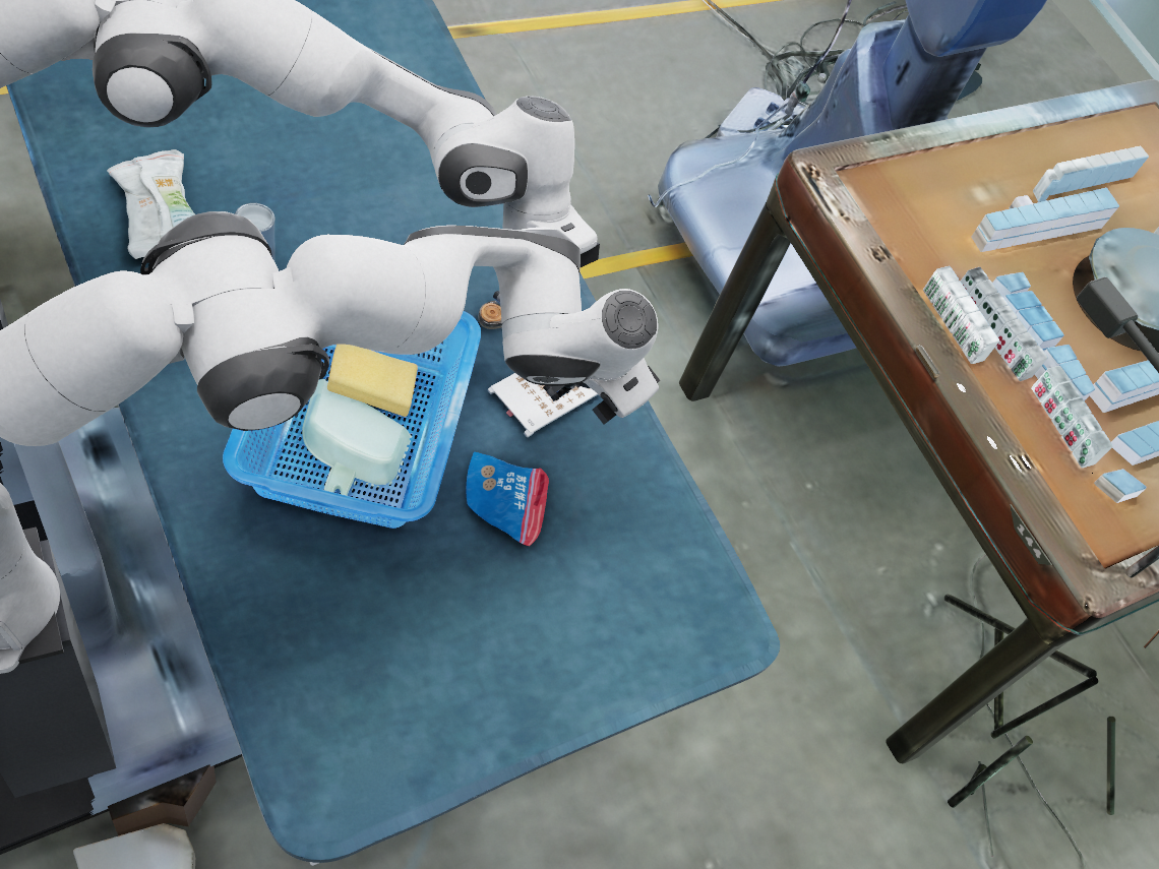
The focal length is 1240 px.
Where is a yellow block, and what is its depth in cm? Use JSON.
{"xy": [360, 383], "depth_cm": 170.8}
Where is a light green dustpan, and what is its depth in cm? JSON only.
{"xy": [370, 432], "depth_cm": 169.3}
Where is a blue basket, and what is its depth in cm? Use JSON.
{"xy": [431, 454], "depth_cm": 165.5}
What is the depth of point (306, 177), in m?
1.929
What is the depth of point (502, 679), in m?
1.587
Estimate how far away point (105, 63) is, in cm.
132.0
